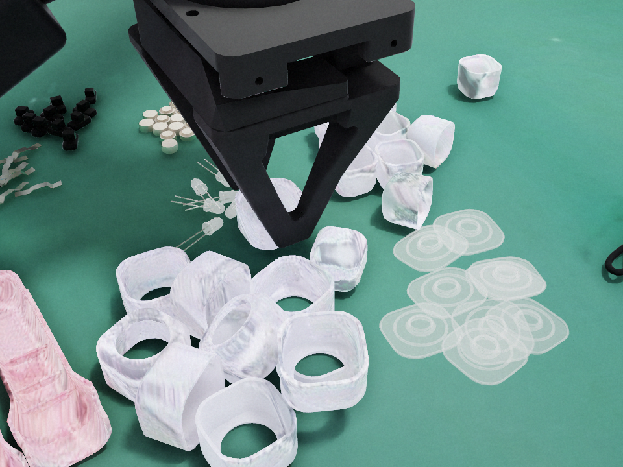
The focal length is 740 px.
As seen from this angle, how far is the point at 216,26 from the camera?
0.212m

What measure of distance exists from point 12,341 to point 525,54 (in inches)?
12.51

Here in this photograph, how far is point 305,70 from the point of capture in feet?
0.778

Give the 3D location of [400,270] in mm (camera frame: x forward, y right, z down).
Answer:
(289, 35, 14)

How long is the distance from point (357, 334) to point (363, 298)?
52 mm

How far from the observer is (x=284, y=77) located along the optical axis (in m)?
0.209

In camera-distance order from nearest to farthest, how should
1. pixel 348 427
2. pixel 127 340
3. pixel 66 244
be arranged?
1. pixel 348 427
2. pixel 127 340
3. pixel 66 244

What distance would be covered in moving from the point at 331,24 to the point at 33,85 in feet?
0.820

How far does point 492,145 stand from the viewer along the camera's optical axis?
355 millimetres

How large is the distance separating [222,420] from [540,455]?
9.9cm

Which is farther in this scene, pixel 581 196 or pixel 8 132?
pixel 8 132

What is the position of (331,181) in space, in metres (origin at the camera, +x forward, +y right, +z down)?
(0.275, 0.008, -0.019)

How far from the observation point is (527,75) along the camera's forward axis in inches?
16.06

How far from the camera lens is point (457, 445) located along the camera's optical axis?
0.228 meters

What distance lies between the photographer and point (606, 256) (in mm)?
293

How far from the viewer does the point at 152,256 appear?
27.7cm

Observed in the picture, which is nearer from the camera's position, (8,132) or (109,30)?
(8,132)
